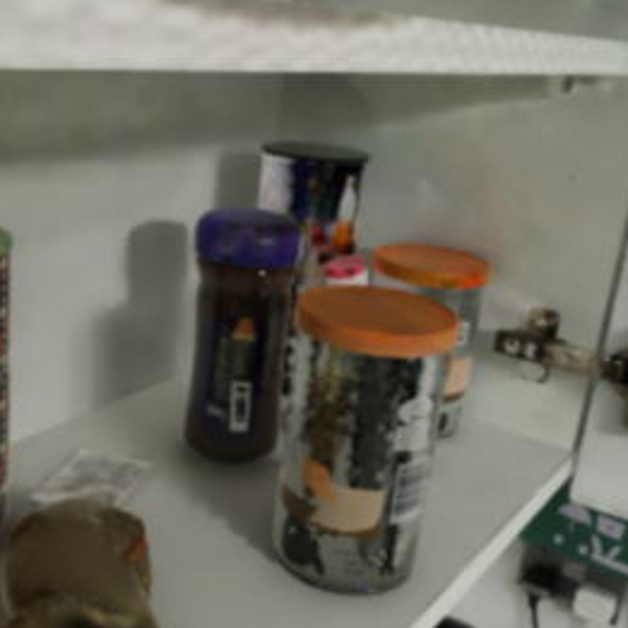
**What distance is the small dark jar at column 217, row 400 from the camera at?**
about 523 millimetres

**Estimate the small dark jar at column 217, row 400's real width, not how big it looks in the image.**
about 54 millimetres

